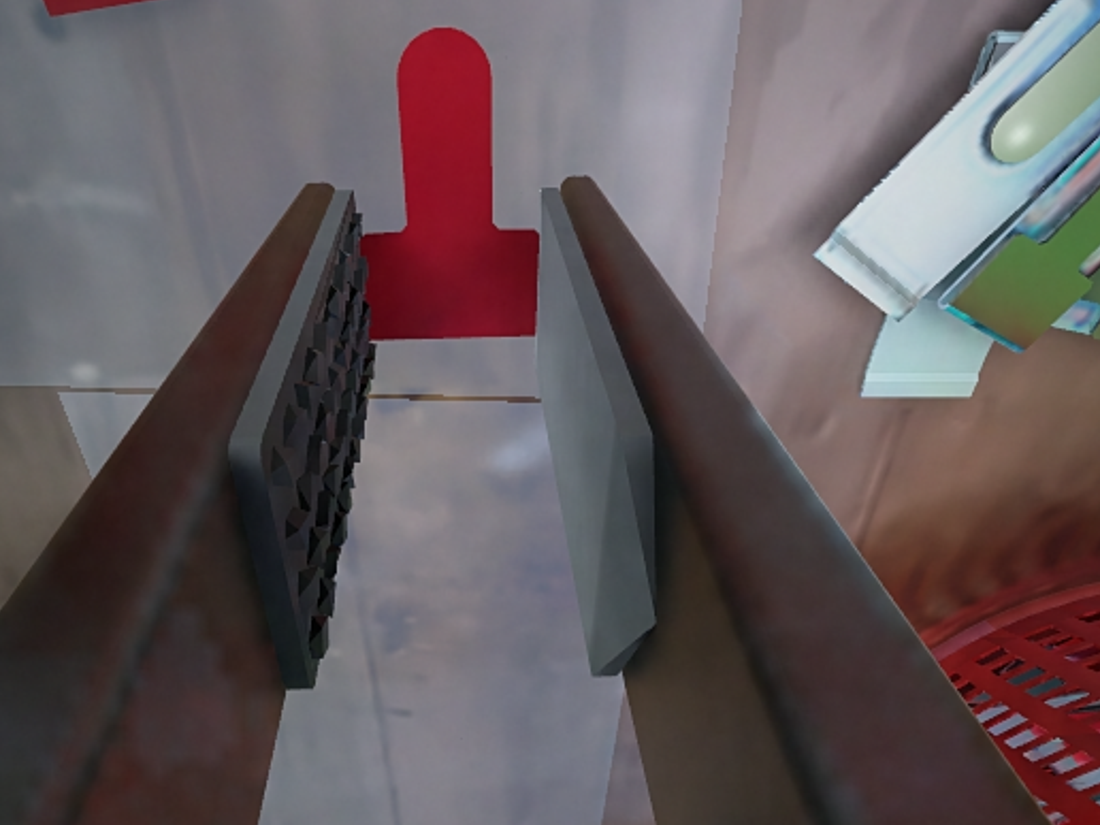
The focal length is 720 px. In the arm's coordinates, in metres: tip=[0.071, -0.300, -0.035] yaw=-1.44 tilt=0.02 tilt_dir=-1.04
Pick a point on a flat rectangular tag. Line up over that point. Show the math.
Flat rectangular tag: at (1022, 297)
Spot straight below the gripper: (448, 203)
Offset right in the picture ≈ 0.096 m
Offset up in the picture ≈ -0.017 m
Picture right, in the arm's axes = (cos(yaw), sin(yaw)) = (cos(-1.44), sin(-1.44)) = (0.130, -0.991)
Picture up, in the arm's axes = (-sin(yaw), cos(yaw)) = (0.991, 0.130)
Move = offset right × picture right + offset up × picture up = 0.096 × (0.130, -0.991) + (-0.017) × (0.991, 0.130) = (-0.004, -0.097) m
Target = tip + move = (0.071, -0.300) + (-0.004, -0.097) = (0.067, -0.397) m
Distance to move = √((-0.004)² + (-0.097)²) = 0.097 m
Lined up to begin with (within 0.02 m)? 0.097 ≥ 0.02, so no
